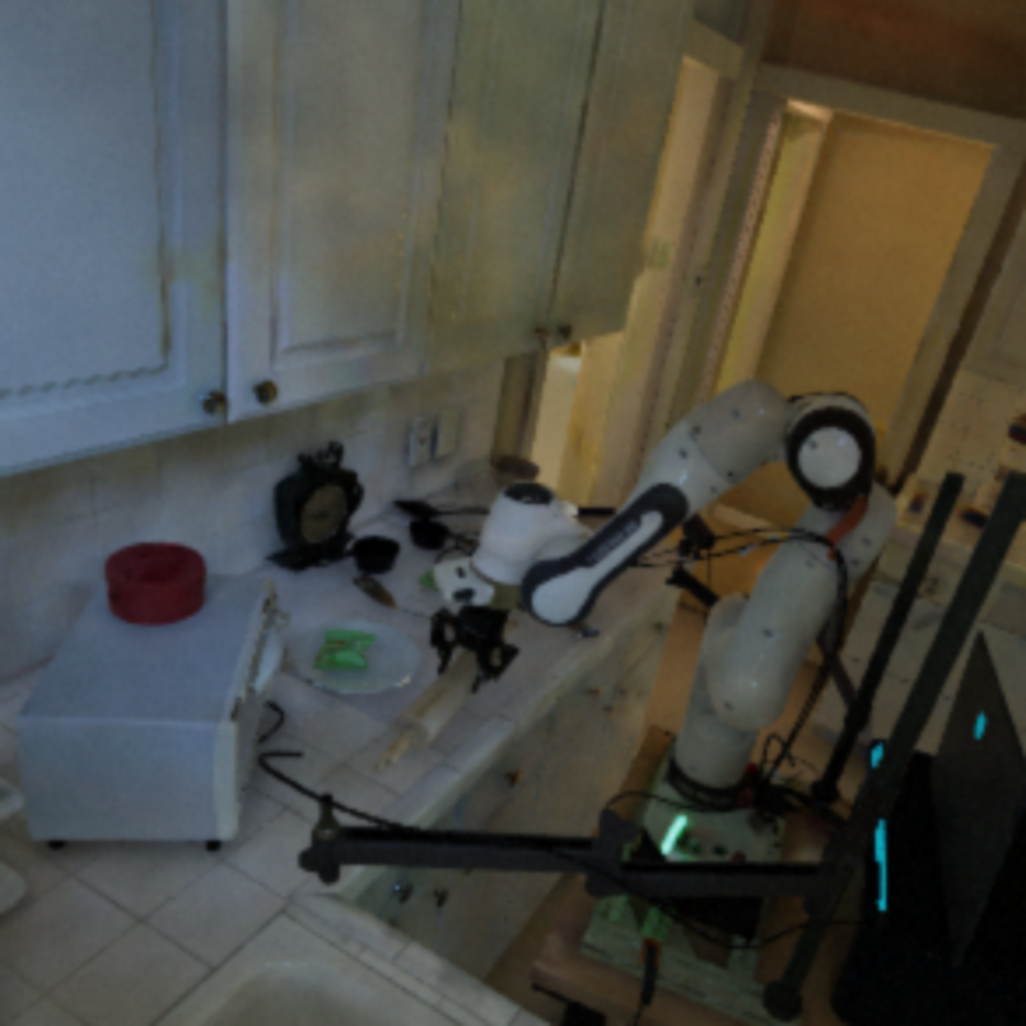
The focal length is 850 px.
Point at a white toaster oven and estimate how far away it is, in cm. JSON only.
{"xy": [155, 772], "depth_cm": 98.3}
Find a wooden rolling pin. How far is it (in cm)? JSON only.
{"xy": [446, 695], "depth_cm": 126.5}
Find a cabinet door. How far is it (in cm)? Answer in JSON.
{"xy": [309, 96], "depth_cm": 96.0}
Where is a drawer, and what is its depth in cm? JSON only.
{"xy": [1024, 618], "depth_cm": 264.1}
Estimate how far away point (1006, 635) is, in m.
2.683
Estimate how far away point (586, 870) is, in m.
0.705
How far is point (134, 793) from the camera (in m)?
0.990
